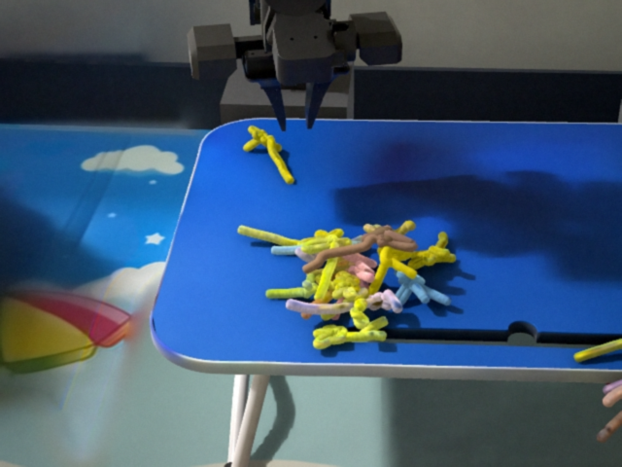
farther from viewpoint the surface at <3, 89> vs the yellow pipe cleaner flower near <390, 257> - the surface at <3, 89>
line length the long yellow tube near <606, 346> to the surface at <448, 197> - 10.1 inches
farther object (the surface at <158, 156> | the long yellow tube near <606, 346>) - the surface at <158, 156>
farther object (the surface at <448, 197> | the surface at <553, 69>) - the surface at <553, 69>
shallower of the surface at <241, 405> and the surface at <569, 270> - the surface at <569, 270>
